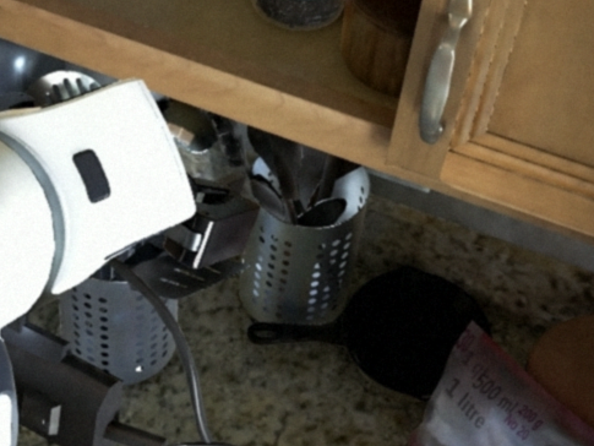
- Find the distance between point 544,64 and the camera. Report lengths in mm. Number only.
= 751
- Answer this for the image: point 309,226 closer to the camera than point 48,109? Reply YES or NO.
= NO.
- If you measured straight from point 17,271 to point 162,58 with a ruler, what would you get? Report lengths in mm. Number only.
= 406
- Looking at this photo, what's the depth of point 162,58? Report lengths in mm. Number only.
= 885
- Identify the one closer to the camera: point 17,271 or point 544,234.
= point 17,271
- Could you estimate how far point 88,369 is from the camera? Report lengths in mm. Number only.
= 585
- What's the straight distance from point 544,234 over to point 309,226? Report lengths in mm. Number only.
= 246
